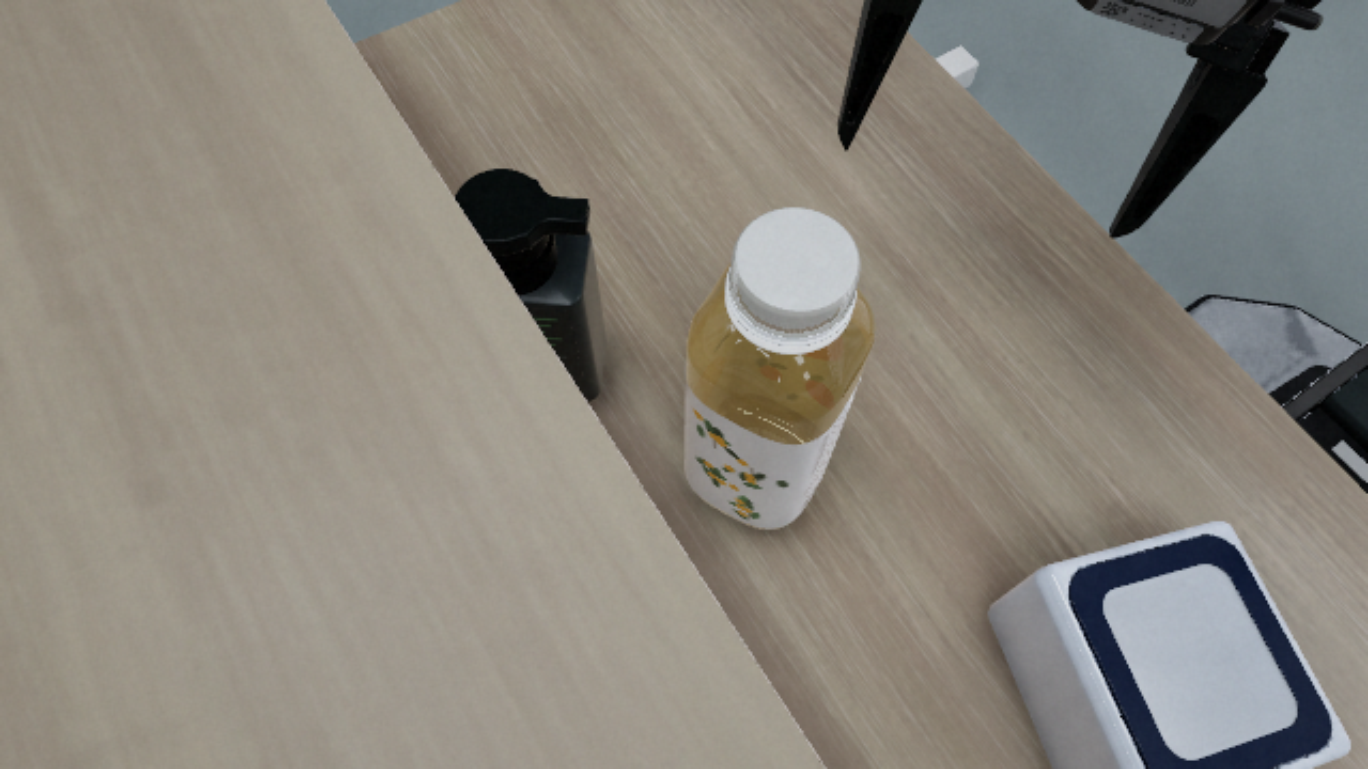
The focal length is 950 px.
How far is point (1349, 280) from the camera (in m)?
1.343
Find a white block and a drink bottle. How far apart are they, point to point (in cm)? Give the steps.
White block: at (1110, 650), depth ≈ 35.0 cm
Drink bottle: at (766, 479), depth ≈ 37.4 cm
Gap across the image ≈ 13.8 cm
Depth gap = 37.4 - 35.0 = 2.4 cm
Total distance = √(gap across the image² + depth gap²) = √(13.8² + 2.4²) = 14.0 cm
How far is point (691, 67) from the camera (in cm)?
56.3
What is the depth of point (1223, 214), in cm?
139.2
